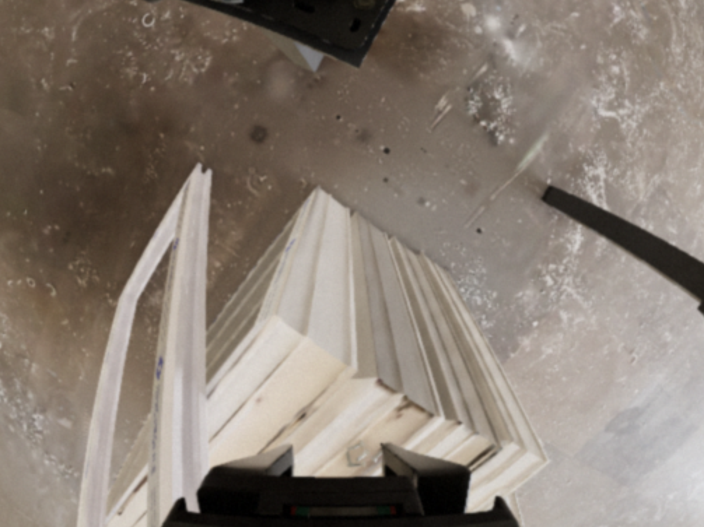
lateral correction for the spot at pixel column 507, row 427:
right
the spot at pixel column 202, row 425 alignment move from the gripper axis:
left by 119 millimeters, then down by 55 millimeters
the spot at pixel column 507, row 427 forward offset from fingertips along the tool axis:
210 millimeters
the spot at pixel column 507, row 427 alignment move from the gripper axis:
right by 189 millimeters, then down by 94 millimeters
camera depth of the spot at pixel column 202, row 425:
348 millimeters
